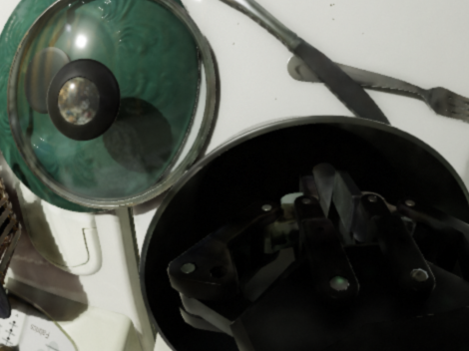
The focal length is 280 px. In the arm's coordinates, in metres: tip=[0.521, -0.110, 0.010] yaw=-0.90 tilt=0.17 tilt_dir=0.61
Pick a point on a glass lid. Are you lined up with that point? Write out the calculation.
Glass lid: at (114, 143)
Spot straight below the gripper: (309, 166)
Gap right in the image ≈ -0.146 m
Gap up in the image ≈ 0.027 m
Image right, in the arm's axes = (cos(yaw), sin(yaw)) = (cos(-0.90), sin(-0.90)) = (0.622, -0.783)
Image up, in the arm's axes = (-sin(yaw), cos(yaw)) = (0.783, 0.622)
Move = gap right × image right + gap up × image up = -0.146 × (0.622, -0.783) + 0.027 × (0.783, 0.622) = (-0.070, 0.131) m
New position = tip + move = (0.521, -0.110) + (-0.070, 0.131) = (0.451, 0.021) m
Length of the move = √((-0.070)² + 0.131²) = 0.149 m
Lined up (within 0.02 m)? 0.149 ≥ 0.02, so no
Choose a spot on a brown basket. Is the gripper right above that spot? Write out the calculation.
Brown basket: at (2, 247)
Spot straight below the gripper: (309, 166)
Gap right in the image ≈ -0.369 m
Gap up in the image ≈ -0.097 m
Image right, in the arm's axes = (cos(yaw), sin(yaw)) = (cos(-0.90), sin(-0.90)) = (0.622, -0.783)
Image up, in the arm's axes = (-sin(yaw), cos(yaw)) = (0.783, 0.622)
Move = gap right × image right + gap up × image up = -0.369 × (0.622, -0.783) + (-0.097) × (0.783, 0.622) = (-0.305, 0.229) m
New position = tip + move = (0.521, -0.110) + (-0.305, 0.229) = (0.216, 0.119) m
Length of the move = √((-0.305)² + 0.229²) = 0.381 m
Lined up (within 0.02 m)? 0.381 ≥ 0.02, so no
